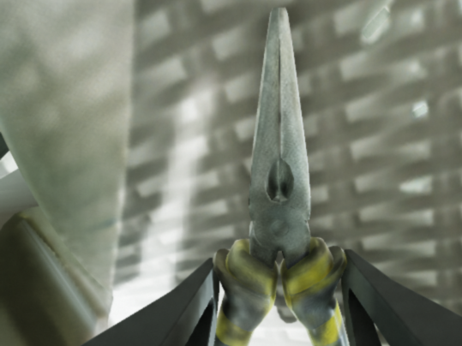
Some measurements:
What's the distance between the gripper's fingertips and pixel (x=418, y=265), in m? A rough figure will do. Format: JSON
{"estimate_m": 0.07}
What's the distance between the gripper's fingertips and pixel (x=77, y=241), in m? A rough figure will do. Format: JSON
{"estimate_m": 0.09}
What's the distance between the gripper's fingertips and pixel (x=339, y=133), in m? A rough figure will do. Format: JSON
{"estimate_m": 0.06}
